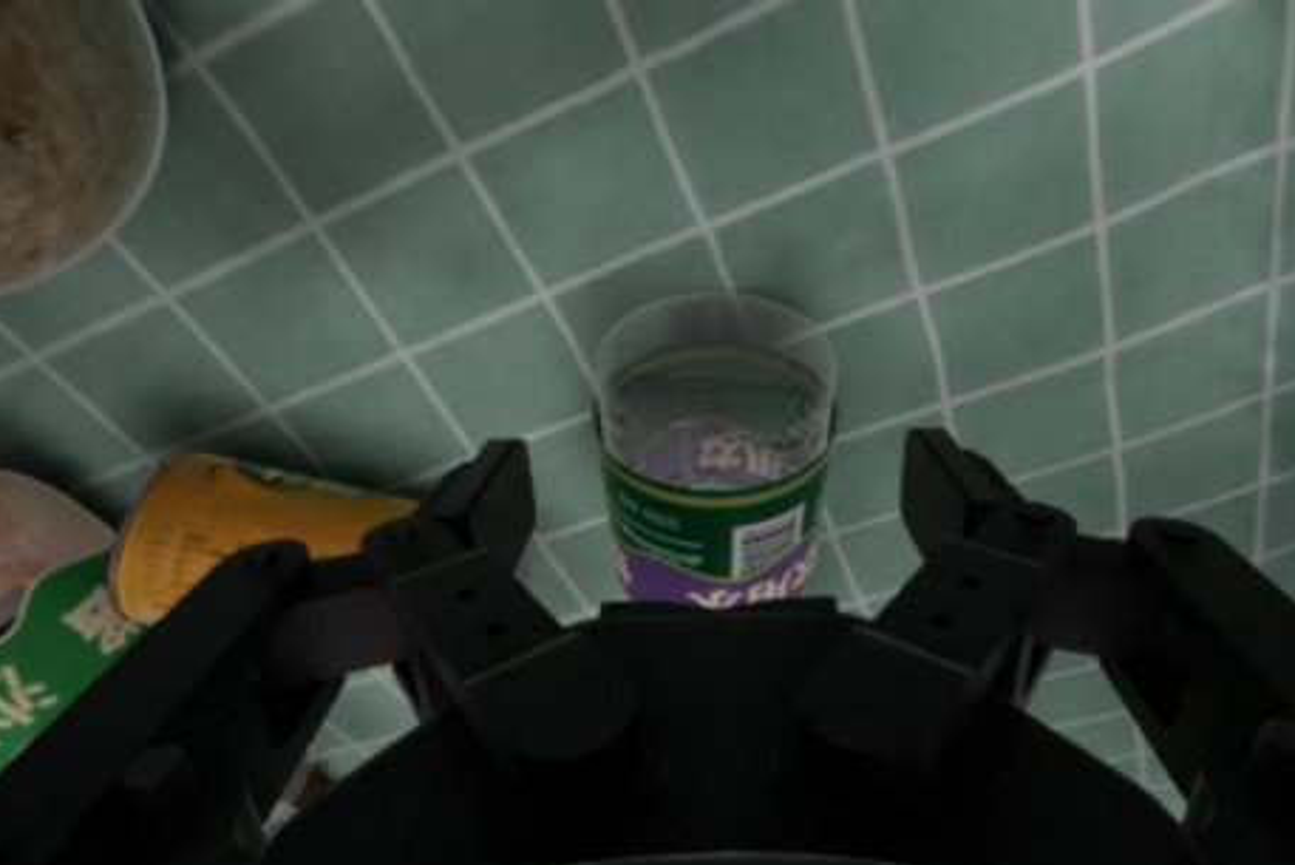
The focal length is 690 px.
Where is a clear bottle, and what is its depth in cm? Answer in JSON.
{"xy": [712, 452], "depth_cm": 14.2}
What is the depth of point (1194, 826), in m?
0.072
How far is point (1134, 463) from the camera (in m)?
0.225
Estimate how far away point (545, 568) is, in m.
0.245
